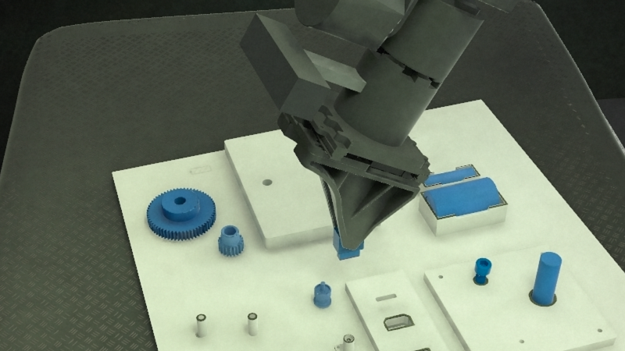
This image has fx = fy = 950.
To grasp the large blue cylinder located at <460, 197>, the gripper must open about 2.9 cm.
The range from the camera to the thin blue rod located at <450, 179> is 86.3 cm.
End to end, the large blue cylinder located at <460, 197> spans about 5.9 cm.
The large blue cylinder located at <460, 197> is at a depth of 81.6 cm.
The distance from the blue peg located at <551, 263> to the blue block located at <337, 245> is 16.2 cm.
